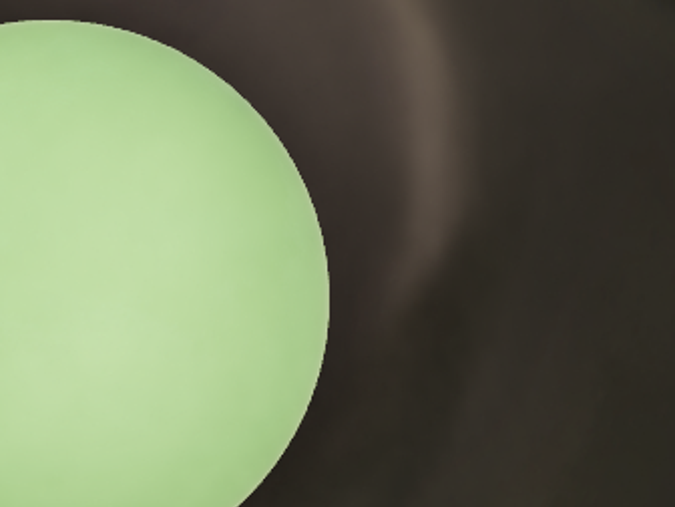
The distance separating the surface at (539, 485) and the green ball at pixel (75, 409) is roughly 7 cm.
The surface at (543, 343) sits 24 cm from the camera.
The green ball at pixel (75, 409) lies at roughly 19 cm from the camera.
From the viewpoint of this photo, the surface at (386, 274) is 25 cm away.
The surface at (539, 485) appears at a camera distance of 23 cm.
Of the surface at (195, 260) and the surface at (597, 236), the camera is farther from the surface at (597, 236).
